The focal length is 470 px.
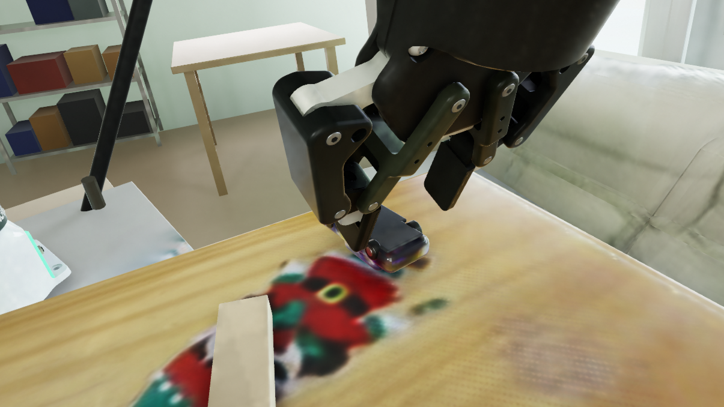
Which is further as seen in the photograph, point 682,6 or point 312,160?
point 682,6

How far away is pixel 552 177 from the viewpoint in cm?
140.5

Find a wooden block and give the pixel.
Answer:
(229, 385)

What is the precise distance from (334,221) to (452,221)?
139 millimetres

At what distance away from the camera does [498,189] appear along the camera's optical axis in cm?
34.0

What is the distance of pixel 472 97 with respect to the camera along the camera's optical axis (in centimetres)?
18.0

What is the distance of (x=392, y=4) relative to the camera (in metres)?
0.138

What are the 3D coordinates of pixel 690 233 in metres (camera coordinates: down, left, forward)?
(0.066, -0.729, 1.039)

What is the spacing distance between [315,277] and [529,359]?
12.2 cm

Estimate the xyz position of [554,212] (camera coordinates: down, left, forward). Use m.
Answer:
(0.027, -0.555, 1.357)

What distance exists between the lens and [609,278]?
0.247 m

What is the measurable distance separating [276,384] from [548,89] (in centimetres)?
17.8

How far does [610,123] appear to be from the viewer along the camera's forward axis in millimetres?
1308

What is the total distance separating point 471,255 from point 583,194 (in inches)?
45.69

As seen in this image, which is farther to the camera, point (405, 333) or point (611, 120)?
point (611, 120)

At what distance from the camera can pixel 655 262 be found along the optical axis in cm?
107.5

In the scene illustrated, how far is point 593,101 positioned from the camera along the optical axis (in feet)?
4.534

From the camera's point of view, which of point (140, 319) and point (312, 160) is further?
point (140, 319)
